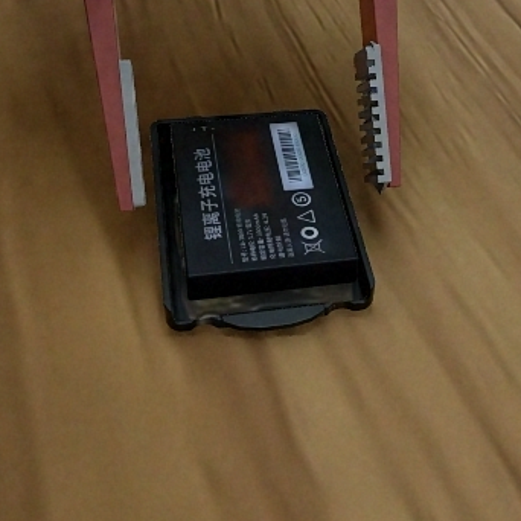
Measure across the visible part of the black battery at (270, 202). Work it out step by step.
True size ≈ 4.9 cm
Endpoints: (179, 212), (341, 195)
Apparent size = sqrt((341 - 179)^2 + (212 - 195)^2) = 163 px
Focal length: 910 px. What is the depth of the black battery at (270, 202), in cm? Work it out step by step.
Distance = focal length * true size / apparent size = 910 * 4.9 / 163 = 27.4 cm
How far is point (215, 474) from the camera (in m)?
0.223
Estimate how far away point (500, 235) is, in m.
0.293
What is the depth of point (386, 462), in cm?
23.0
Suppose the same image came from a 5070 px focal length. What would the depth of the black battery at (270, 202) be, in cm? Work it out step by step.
Distance = focal length * true size / apparent size = 5070 * 4.9 / 163 = 152.4 cm
